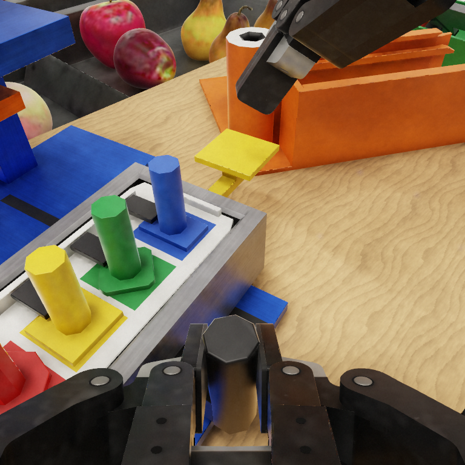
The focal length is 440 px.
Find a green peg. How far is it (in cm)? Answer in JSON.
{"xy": [110, 215], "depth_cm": 16.2}
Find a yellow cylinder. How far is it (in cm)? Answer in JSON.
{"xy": [61, 291], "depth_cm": 15.0}
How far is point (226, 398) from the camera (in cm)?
15.4
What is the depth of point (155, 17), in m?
0.748
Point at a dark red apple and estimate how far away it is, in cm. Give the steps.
Position in the image: (149, 60)
Edges: (115, 69), (170, 46)
Size in pixels = sqrt((170 - 115)**2 + (69 - 46)**2) = 60 px
Real size ~ 7.9 cm
Distance from the camera = focal length * real size / size in pixels = 440 * 7.9 / 60 = 57.9 cm
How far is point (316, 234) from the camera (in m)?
0.276
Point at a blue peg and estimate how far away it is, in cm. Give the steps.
Position in the image: (177, 226)
Edges: (149, 173), (184, 251)
Size in pixels = sqrt((184 - 149)**2 + (251 - 173)**2) = 85 px
Real size ~ 3.9 cm
Distance from the camera = focal length * real size / size in pixels = 440 * 3.9 / 85 = 20.2 cm
